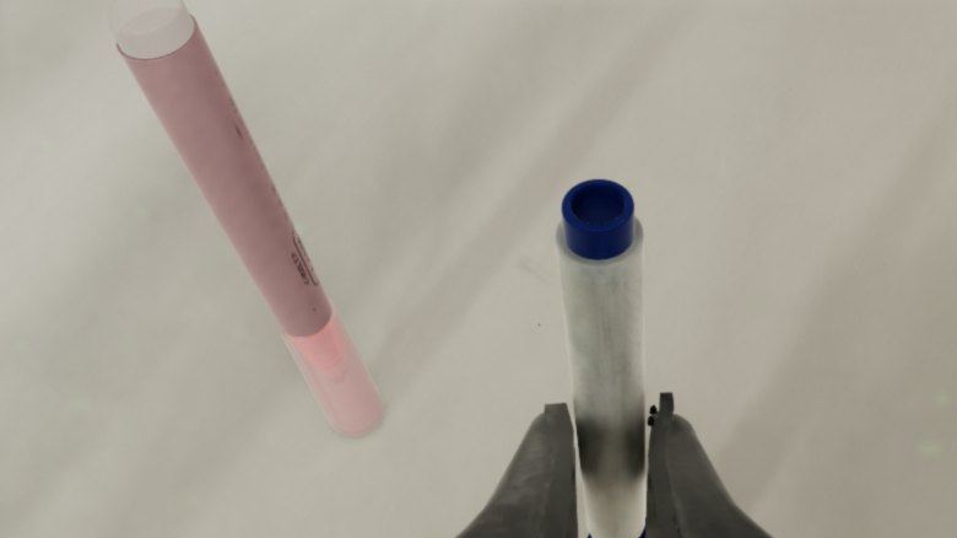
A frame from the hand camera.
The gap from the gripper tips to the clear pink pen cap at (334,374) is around 106mm.
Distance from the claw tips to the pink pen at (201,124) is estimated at 80mm.
